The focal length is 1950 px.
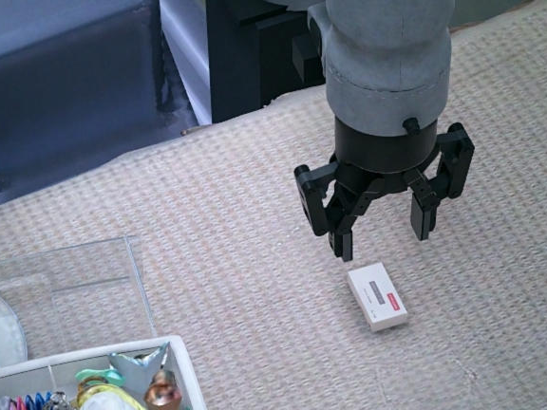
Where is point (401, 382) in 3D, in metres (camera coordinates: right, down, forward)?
(0.101, 0.140, 1.536)

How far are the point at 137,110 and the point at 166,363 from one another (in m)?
0.610

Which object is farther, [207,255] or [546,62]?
[546,62]

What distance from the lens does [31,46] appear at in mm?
1765

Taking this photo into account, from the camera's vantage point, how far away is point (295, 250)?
1.626 m

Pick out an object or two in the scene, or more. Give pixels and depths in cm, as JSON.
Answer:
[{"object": "shiny brown wrapper", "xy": [162, 396], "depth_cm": 126.6}]

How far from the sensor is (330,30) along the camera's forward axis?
4.472 feet

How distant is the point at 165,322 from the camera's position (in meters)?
1.579

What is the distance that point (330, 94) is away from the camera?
138.5cm

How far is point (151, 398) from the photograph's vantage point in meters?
1.267

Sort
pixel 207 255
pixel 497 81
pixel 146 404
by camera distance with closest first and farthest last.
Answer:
pixel 146 404
pixel 207 255
pixel 497 81

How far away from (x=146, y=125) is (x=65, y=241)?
0.299m

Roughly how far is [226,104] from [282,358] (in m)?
0.505

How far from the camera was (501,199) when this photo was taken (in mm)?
1660

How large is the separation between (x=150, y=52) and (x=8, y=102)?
0.146 metres

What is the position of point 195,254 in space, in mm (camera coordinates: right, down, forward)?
(-65, 42, 1624)

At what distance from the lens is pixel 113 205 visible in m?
1.660

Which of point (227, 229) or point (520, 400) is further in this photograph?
point (227, 229)
